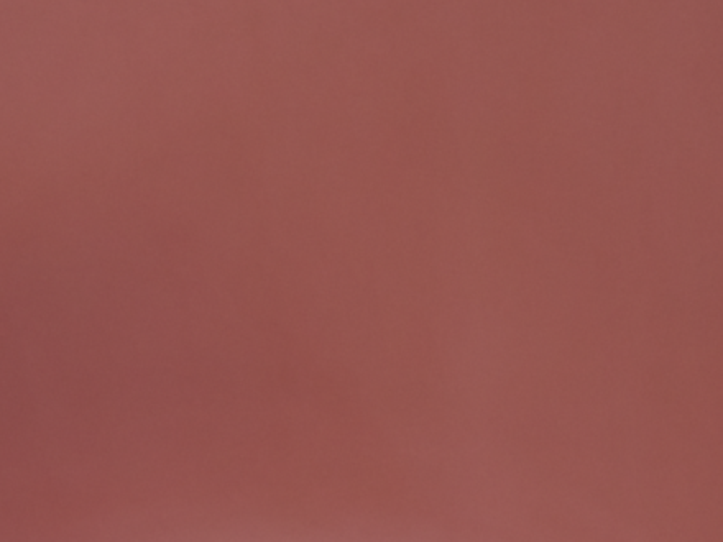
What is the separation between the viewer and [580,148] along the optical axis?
266 mm

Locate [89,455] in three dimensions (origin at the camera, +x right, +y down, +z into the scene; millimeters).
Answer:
(-29, 20, 324)

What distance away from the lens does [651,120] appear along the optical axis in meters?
0.257

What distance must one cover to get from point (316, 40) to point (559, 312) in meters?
0.038

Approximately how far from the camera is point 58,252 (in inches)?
11.74

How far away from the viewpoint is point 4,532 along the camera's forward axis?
0.332 m

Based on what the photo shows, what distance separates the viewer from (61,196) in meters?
0.292

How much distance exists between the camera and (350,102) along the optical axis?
0.904 feet

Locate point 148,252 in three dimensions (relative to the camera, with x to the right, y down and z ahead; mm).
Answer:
(-21, -2, 298)

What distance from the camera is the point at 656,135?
0.258 meters

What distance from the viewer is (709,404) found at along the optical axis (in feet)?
0.924

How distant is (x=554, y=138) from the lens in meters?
0.267

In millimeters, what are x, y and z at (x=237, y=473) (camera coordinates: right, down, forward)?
(-14, 22, 328)
